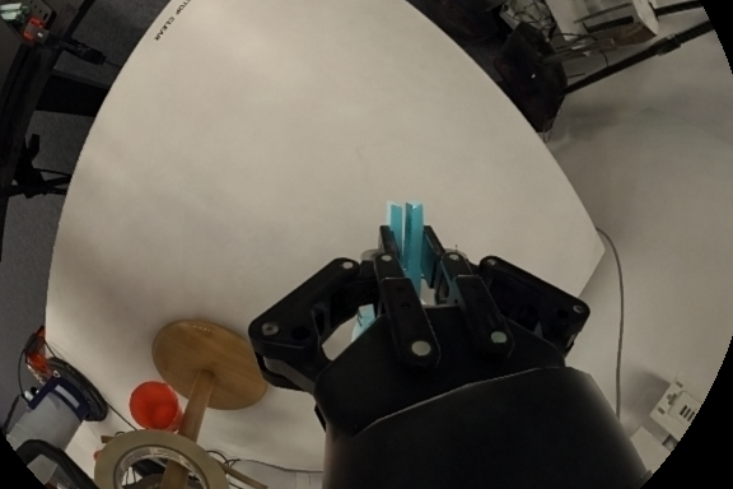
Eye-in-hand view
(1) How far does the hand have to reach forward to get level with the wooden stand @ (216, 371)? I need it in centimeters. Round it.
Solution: 4 cm
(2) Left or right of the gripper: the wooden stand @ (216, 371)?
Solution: Left
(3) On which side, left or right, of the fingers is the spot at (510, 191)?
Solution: Right
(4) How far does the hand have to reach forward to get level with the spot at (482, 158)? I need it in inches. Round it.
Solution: 6 in
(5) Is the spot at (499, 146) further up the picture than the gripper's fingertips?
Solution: Yes
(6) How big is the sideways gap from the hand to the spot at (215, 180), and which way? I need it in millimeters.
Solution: 166 mm to the left
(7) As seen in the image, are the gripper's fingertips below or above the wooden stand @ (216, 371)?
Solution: Above
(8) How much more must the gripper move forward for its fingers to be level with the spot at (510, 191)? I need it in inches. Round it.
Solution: 6 in
